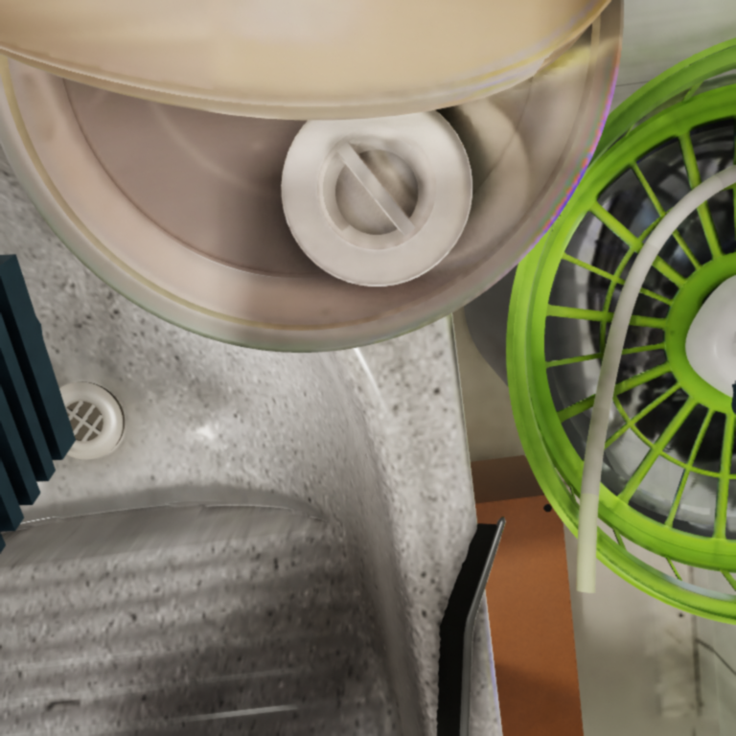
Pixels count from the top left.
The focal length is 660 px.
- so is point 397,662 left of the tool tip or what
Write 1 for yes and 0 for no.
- 0
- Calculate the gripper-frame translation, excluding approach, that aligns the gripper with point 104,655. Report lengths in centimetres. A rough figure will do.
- Correction is 17 cm left and 32 cm down.
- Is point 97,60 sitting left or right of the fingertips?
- It's left for point 97,60.
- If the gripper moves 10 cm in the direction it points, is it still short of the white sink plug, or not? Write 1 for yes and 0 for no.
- 0
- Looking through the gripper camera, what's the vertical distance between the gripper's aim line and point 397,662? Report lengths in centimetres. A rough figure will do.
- Nudge it 29 cm down.
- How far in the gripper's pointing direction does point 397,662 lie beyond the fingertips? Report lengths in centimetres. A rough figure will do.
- 17 cm from the fingertips.
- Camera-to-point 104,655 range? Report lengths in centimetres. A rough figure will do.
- The depth is 41 cm.
